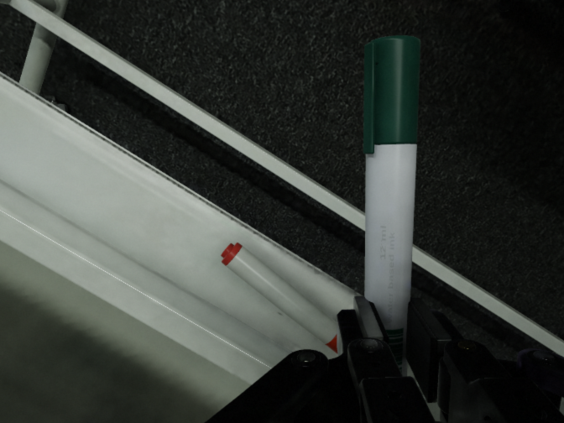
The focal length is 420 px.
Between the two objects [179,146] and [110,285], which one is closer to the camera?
[110,285]

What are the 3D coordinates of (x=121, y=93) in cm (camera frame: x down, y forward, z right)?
(-25.8, 96.2, -35.5)

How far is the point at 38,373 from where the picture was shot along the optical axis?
0.506 metres

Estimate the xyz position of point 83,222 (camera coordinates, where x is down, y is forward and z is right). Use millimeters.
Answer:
(9, 303, -141)

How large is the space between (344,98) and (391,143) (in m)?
0.777

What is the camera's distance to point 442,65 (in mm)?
829

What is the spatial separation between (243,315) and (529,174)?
79.4 centimetres

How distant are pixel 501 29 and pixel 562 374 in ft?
2.834

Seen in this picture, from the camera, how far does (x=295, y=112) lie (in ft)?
2.973

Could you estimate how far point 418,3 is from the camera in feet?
2.643

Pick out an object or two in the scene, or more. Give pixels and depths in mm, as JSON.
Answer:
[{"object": "marker", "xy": [381, 255], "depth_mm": 144}, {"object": "whiteboard", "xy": [122, 255], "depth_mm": 299}]

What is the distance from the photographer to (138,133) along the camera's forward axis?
0.983 meters

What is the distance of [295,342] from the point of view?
0.996 feet

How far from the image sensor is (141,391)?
55.5 cm

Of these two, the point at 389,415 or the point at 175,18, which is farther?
the point at 175,18

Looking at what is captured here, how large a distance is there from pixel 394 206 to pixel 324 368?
0.203 ft

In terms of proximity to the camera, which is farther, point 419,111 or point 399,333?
point 419,111

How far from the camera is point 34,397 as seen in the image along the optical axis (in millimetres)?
480
